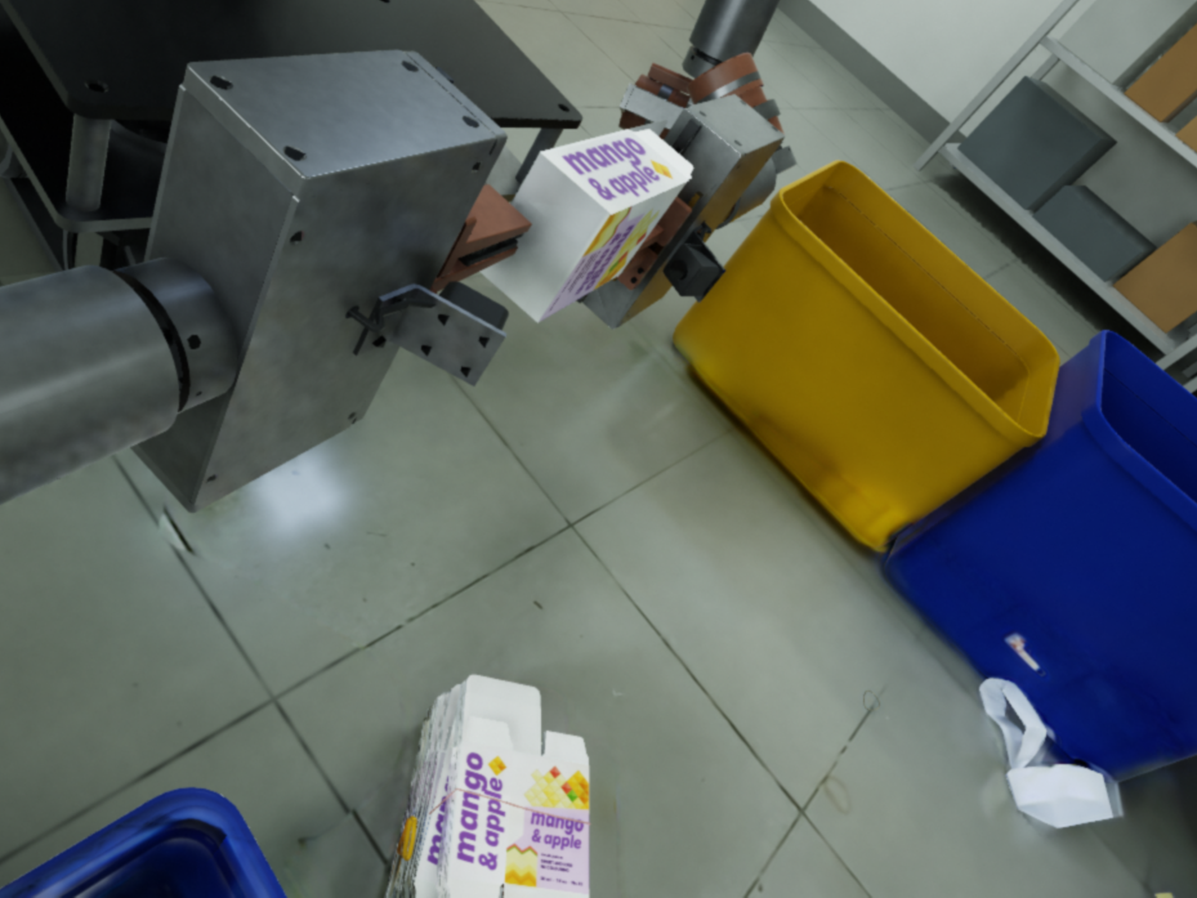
A straight line from the yellow crate near (954, 383) to the white paper scrap near (1040, 795) would be 53.7 cm long.
The length of the white paper scrap near (1040, 795) is about 11.2 cm.
The breadth of the yellow crate near (954, 383) is about 46.9 cm.
